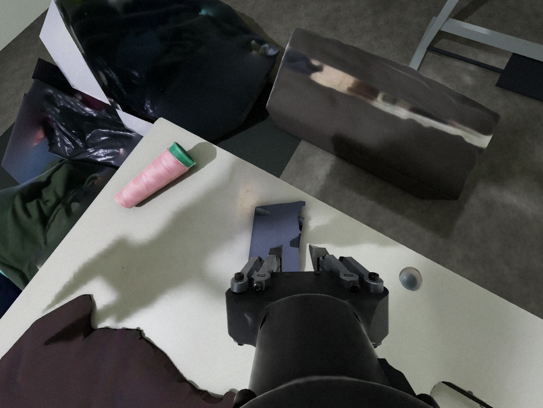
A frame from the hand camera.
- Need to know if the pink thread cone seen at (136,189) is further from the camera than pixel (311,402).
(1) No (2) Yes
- (2) Yes
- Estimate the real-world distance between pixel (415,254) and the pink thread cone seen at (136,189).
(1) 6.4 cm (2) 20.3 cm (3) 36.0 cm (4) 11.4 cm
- (3) 36.0 cm
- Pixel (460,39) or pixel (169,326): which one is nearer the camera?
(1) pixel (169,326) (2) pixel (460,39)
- (1) pixel (169,326)
